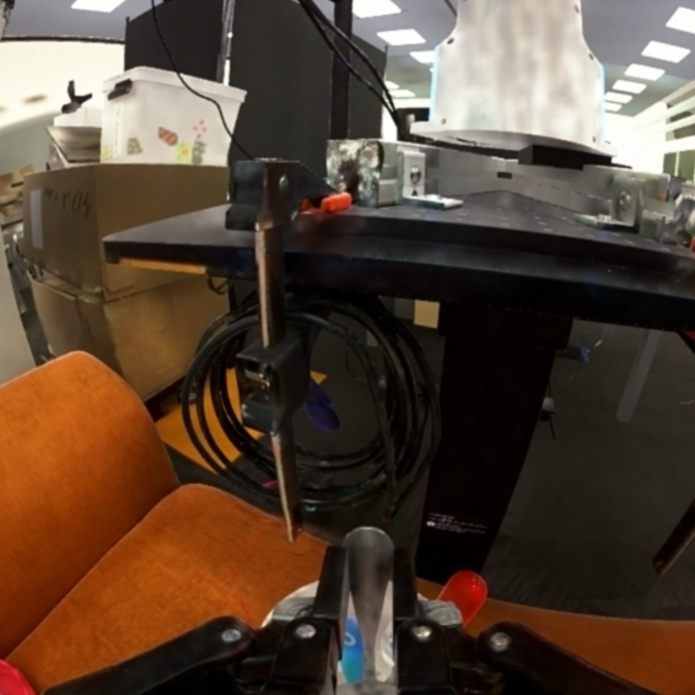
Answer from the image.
Prompt: Range to the black cables at pixel 227,464? (in cm)
Response: ~27.8 centimetres.

Prompt: So which is further, point 400,127 or point 86,161?
Response: Point 86,161.

Prompt: How far off is point 445,189 from whoever took this picture? (in cm)
Response: ~30.4 centimetres.

Prompt: closer one? point 534,7 / point 578,624
Response: Point 534,7.

Prompt: How far is point 253,410 from where the picture was taken? (in cm)
Response: ~18.8 centimetres.

Prompt: From this vantage point, how far off is point 520,537? (in cm)
Response: ~77.0 centimetres.

